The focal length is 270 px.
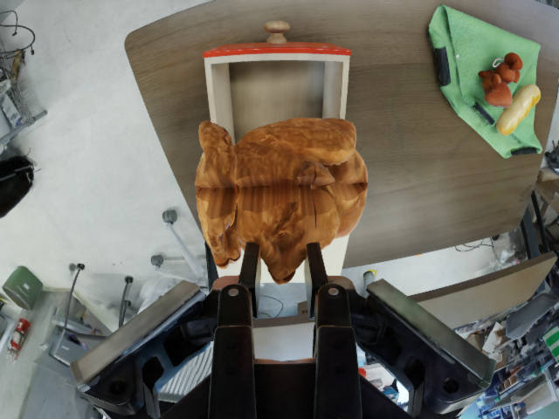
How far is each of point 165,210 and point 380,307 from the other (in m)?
1.305

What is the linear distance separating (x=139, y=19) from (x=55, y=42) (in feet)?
1.466

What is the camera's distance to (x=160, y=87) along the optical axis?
0.284m

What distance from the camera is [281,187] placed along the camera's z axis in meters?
0.158

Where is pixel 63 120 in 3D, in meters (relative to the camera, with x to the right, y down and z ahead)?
(-1.022, -0.423, 0.961)

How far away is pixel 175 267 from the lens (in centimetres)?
153.5

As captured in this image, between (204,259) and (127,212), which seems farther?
(204,259)

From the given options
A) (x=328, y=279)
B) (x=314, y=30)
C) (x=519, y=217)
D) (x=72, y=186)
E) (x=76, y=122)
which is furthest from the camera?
(x=72, y=186)

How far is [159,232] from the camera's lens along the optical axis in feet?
4.491

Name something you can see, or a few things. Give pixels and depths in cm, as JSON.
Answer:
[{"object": "reddish-brown plush toy", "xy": [510, 65], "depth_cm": 20.7}, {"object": "yellow bread roll", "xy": [532, 92], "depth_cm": 23.8}]

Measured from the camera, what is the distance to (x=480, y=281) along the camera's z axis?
13.02 inches

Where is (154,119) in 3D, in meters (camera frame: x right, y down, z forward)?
(-0.158, -0.114, 0.308)

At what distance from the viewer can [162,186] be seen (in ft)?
3.926

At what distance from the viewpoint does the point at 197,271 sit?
1.302m

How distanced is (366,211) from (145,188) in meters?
1.121

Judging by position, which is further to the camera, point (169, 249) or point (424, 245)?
point (169, 249)

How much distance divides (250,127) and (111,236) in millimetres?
1466

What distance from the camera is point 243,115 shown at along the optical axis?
296 millimetres
